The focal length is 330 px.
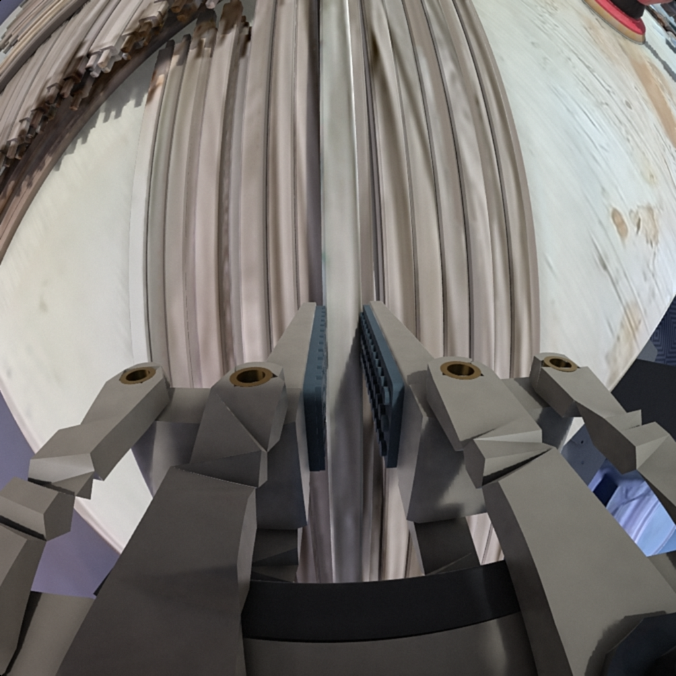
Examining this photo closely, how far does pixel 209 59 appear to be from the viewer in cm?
14.0

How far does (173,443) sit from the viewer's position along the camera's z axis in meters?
0.041

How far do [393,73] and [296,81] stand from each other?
4.8 cm

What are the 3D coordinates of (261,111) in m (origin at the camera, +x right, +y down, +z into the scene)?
(-0.037, -0.109, 0.129)

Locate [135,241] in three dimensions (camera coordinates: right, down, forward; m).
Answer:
(-0.110, -0.052, 0.151)

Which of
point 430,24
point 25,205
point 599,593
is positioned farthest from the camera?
point 25,205

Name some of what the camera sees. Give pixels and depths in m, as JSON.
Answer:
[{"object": "long thin stick", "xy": [333, 204], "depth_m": 0.099}, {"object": "wooden stick", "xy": [445, 46], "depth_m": 0.124}]

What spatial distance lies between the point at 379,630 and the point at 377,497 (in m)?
0.143

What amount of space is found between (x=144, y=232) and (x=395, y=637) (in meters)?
0.190

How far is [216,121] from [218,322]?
0.106 meters

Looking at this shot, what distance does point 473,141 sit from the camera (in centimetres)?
13.0

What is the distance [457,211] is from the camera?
0.133m

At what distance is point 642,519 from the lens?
623 millimetres

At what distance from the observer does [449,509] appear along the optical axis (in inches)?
1.87

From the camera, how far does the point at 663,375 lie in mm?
365

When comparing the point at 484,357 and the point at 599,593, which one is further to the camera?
the point at 484,357

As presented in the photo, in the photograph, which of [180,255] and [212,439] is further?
[180,255]

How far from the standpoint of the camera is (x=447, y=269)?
13.5 cm
